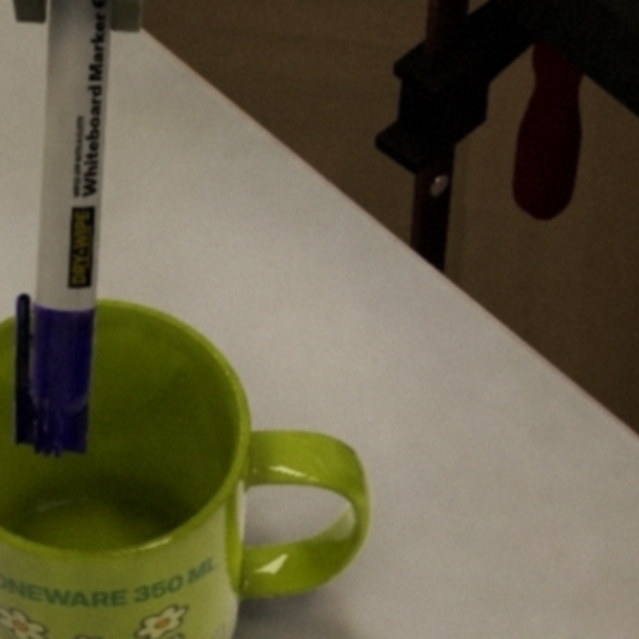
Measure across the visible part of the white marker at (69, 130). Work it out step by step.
Physical size: about 1.5 cm
Edge pixels: (43, 129), (104, 132)
Size in the image = sqrt((104 - 43)^2 + (132 - 129)^2) = 61 px
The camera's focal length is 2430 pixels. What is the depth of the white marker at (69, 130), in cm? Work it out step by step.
Distance from the camera = focal length * physical size / size in the image = 2430 * 1.5 / 61 = 59.8 cm
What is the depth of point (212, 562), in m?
0.66
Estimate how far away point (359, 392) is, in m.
0.78
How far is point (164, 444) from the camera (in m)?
0.72
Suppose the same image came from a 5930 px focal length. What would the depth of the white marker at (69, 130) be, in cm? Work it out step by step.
Distance from the camera = focal length * physical size / size in the image = 5930 * 1.5 / 61 = 145.8 cm
